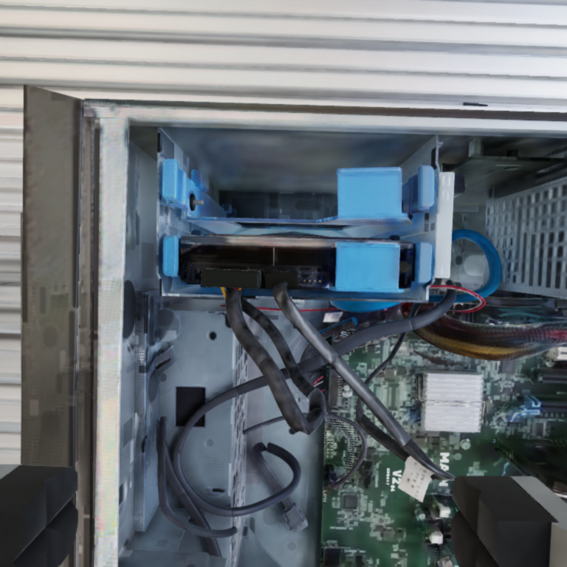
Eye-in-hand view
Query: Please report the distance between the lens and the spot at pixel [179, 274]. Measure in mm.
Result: Approximately 184 mm.
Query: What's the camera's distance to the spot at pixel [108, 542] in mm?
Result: That's 162 mm.
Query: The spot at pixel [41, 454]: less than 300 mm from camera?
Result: Yes
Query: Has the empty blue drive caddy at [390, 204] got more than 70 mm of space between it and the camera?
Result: Yes
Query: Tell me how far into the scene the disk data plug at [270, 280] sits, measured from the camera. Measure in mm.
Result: Around 165 mm.
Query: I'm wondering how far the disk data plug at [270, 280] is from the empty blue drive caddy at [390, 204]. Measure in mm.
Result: About 58 mm, straight-line.
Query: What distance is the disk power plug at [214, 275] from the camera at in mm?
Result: Depth: 163 mm.
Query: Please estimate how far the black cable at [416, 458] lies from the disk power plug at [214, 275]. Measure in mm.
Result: It comes to 105 mm.
